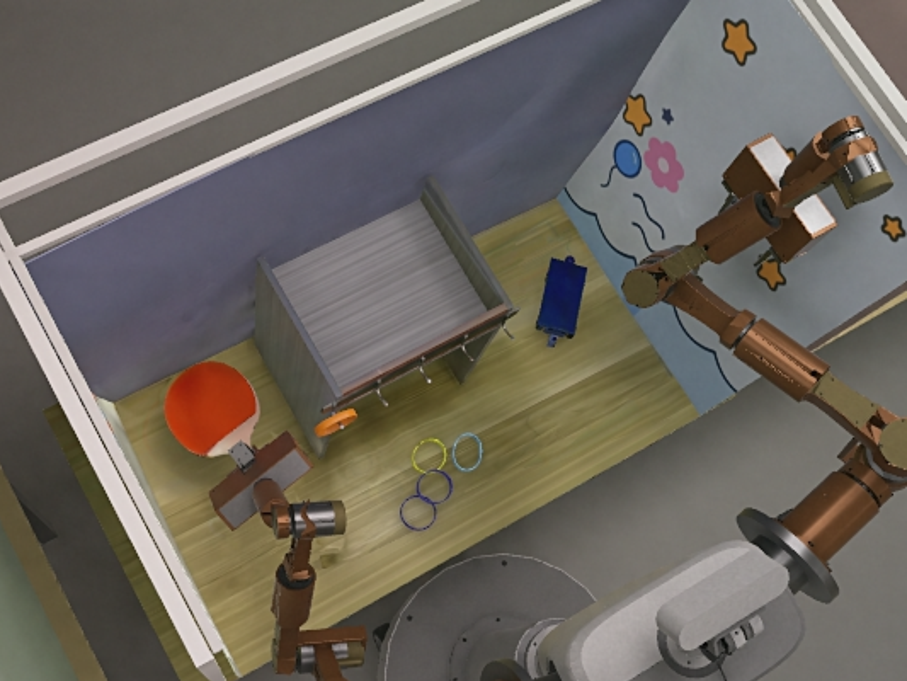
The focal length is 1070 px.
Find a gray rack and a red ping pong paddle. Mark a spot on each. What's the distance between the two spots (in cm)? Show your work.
Gray rack: at (349, 348), depth ≈ 171.3 cm
Red ping pong paddle: at (208, 400), depth ≈ 176.7 cm
Difference in the image plane ≈ 24.9 cm
Depth difference = 176.7 − 171.3 = 5.4 cm
Straight-line distance = √(difference in the image plane² + depth difference²) = √(24.9² + 5.4²) = 25.5 cm
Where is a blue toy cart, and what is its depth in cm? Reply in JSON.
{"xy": [557, 320], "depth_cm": 206.9}
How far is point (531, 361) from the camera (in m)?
2.089
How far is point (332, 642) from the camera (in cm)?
167.6
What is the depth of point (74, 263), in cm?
128.3
